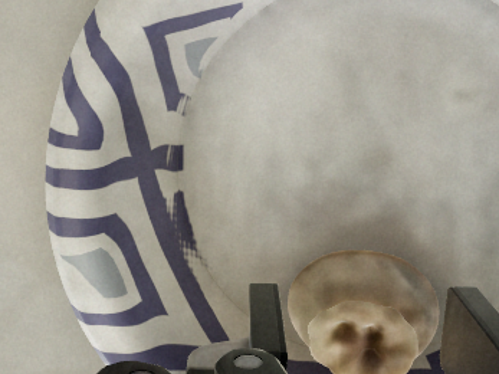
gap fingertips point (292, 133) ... 5.0 cm
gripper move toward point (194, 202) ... left: 4.1 cm, up: 2.6 cm, forward: 1.6 cm
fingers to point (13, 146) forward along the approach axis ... 2.1 cm
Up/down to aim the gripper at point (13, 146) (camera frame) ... up
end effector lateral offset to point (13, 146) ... left: 8.8 cm
